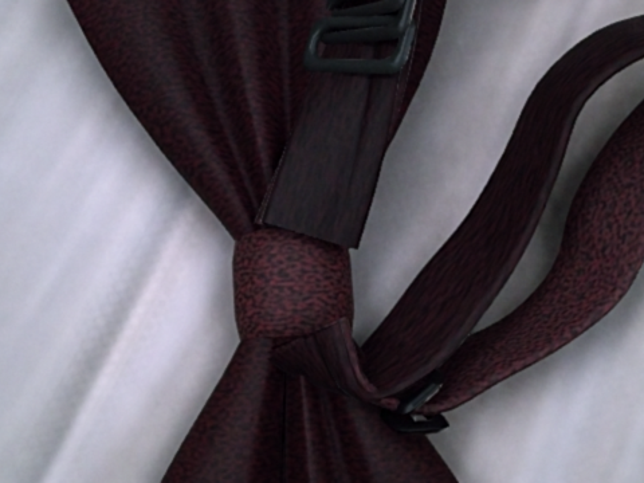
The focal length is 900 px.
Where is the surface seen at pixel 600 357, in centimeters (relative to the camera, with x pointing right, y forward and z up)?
(3.7, 12.1, -1.5)

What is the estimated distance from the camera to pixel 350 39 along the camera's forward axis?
0.111 meters

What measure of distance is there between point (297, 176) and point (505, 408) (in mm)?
41

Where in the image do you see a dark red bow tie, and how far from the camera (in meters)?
(283, 405), 0.114 meters

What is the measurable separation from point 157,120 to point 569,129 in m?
0.051

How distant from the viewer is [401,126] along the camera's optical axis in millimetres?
128

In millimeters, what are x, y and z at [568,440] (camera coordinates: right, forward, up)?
(32, 118, -26)

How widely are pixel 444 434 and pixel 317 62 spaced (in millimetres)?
51

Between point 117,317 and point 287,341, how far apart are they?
27mm

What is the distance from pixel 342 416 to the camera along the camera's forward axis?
0.357 feet

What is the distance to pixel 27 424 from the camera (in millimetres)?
119

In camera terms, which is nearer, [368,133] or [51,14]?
[368,133]

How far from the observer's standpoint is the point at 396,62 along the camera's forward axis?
10.5cm

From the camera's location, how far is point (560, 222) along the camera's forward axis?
0.125 metres

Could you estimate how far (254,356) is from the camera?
11.0cm

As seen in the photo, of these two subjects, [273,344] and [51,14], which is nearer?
[273,344]

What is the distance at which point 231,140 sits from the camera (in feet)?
0.384
